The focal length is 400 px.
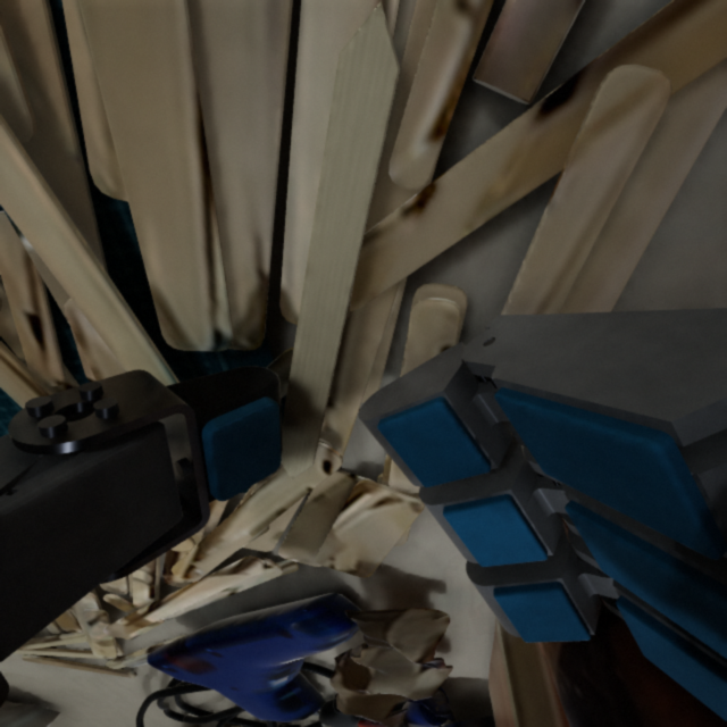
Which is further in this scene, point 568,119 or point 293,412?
point 293,412

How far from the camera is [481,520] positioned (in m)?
0.098

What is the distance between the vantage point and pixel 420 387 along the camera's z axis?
0.304 ft

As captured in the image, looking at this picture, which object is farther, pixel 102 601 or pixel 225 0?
pixel 102 601

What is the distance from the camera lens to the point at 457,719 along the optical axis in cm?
30.4

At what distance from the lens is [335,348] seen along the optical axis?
101mm

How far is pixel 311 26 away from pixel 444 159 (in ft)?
0.116

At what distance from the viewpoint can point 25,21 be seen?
72 mm

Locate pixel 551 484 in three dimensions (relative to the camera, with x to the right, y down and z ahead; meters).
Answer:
(0.046, 0.030, 0.098)

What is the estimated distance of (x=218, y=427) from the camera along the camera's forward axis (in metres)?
0.082

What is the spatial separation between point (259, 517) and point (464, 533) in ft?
0.261

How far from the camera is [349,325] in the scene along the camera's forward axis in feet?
0.350

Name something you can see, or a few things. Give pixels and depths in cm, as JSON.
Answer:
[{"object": "long popsicle stick", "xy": [361, 98], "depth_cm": 7.5}, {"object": "blue glue gun", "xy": [278, 643], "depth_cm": 17.4}, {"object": "pale stick", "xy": [28, 182], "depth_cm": 7.9}]

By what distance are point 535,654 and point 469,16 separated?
0.756ft

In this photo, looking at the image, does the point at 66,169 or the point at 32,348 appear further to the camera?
the point at 32,348

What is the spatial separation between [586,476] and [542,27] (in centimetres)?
7.7

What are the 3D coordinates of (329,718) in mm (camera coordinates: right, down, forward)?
(-23, 245, 274)

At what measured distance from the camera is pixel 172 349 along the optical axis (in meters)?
0.114
